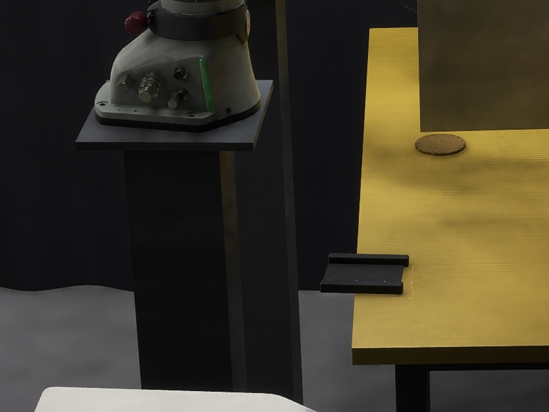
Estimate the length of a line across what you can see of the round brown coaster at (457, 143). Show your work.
True size ≈ 7.8 cm
Opposite edges: (414, 144), (466, 144)
Apparent size = 466 - 414 = 52 px
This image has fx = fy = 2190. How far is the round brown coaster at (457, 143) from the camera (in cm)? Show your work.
Distance = focal length · true size / apparent size = 2190 · 7.8 / 52 = 328.5 cm
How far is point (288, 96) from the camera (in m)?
3.71
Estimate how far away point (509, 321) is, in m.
2.81
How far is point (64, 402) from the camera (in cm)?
266.7
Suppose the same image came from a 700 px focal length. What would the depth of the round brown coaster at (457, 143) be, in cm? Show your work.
Distance = focal length · true size / apparent size = 700 · 7.8 / 52 = 105.0 cm
